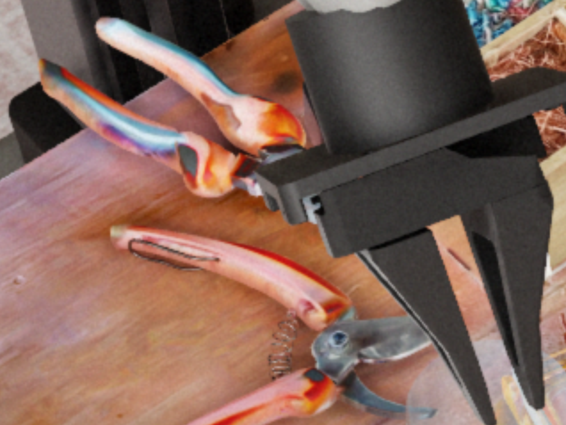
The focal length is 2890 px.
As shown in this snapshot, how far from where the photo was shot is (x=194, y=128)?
128.8cm

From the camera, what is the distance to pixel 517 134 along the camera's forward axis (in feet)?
3.122

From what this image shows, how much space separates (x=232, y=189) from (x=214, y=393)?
104mm

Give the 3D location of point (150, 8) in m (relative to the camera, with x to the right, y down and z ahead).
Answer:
(-0.085, -0.131, 1.838)

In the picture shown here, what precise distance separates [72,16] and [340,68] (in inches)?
37.09

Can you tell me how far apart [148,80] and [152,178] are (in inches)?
24.70

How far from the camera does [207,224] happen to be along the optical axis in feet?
4.100

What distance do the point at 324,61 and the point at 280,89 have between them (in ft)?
1.272

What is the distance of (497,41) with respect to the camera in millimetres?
1214

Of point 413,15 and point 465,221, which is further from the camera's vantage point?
point 465,221

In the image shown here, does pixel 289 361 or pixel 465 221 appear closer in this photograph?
pixel 465 221

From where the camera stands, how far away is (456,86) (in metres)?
0.907

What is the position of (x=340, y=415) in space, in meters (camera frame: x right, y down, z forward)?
(0.023, 0.082, 1.172)

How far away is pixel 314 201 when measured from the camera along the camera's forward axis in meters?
0.906

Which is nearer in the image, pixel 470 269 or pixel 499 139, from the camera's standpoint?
pixel 499 139

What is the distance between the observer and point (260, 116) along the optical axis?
1.252 metres

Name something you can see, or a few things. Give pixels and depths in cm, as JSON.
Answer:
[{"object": "pliers", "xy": [253, 120], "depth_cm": 125.2}, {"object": "pruning shears", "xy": [335, 315], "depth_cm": 119.0}]

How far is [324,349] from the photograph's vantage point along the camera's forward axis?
46.52 inches
